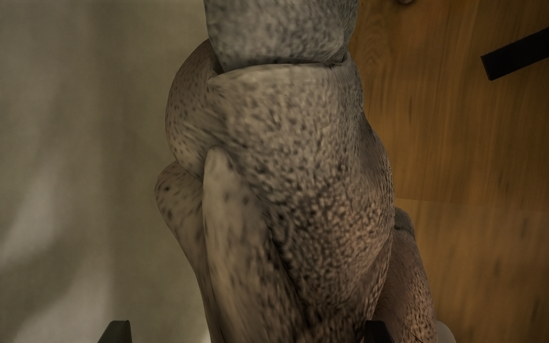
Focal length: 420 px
> In this picture, how far from the camera is point <484, 156>? Tell me briefly.
About 47.4 inches from the camera.
> i need the depth for point <516, 4>
Tell me briefly.
43.0 inches.
> how far away is point <243, 50> from point <78, 58>
Answer in a sentence.
They're about 3.1 inches apart.
> Could you estimate how far point <243, 50> is from the camera? Tell me briefly.
4.9 inches.
> how far behind point <235, 31>, depth-wise, is point <78, 58>? Answer in a sentence.
That's about 1.7 inches.
> Distance of point <60, 248> from camera < 3.7 inches?
No.
